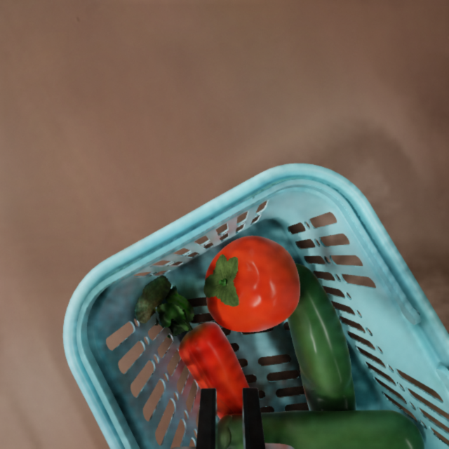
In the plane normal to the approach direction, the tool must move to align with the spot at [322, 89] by 10.6 cm to the right and 19.9 cm up.
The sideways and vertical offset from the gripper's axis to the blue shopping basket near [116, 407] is 6.5 cm to the left and 2.7 cm down.
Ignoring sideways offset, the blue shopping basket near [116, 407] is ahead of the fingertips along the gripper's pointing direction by 3.6 cm.
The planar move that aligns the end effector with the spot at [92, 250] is 14.3 cm to the left and 2.7 cm up.
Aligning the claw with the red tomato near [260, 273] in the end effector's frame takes 2.6 cm to the right and 2.9 cm up.
